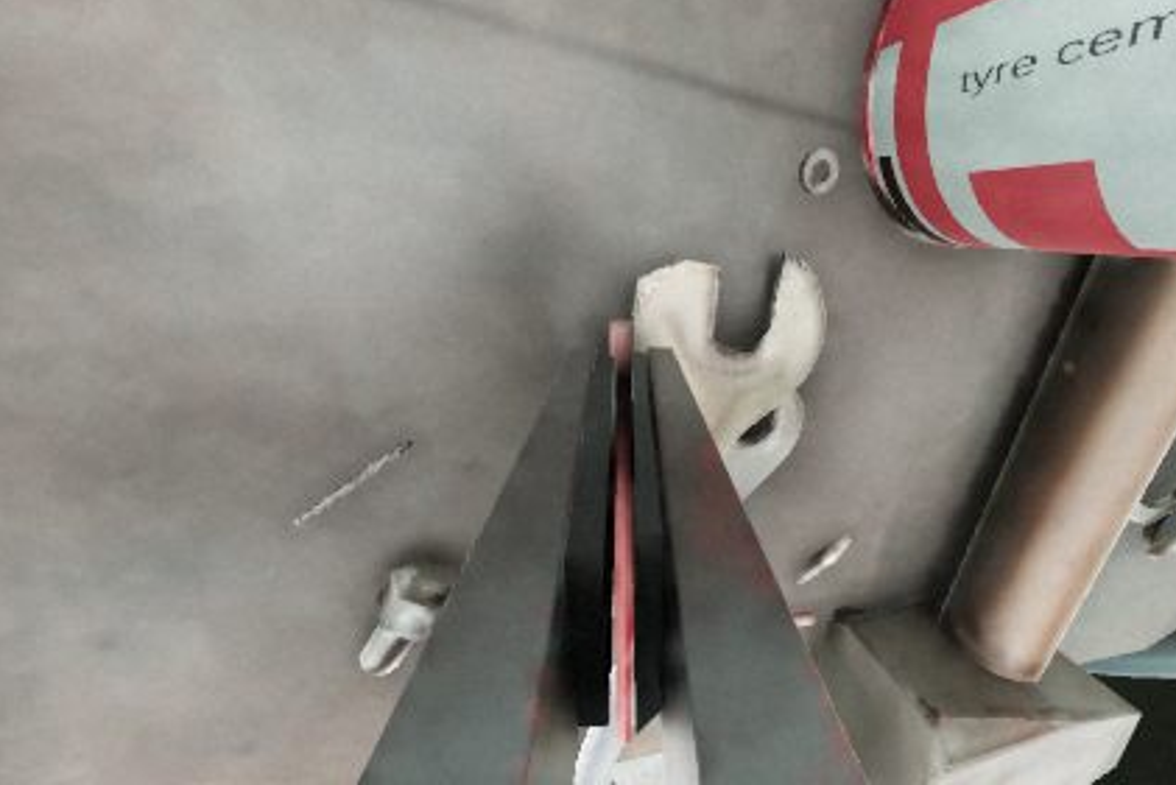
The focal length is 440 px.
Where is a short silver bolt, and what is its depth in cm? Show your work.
Pixel: (406, 613)
Endpoints: (373, 675), (429, 561)
Size in the image = √((429 - 373)² + (675 - 561)²) = 127 px
True size ≈ 2.9 cm
Distance = focal length × true size / size in the image = 440 × 2.9 / 127 = 10.0 cm
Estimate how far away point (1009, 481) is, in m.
0.14
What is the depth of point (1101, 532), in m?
0.13
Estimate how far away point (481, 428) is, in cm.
10.0
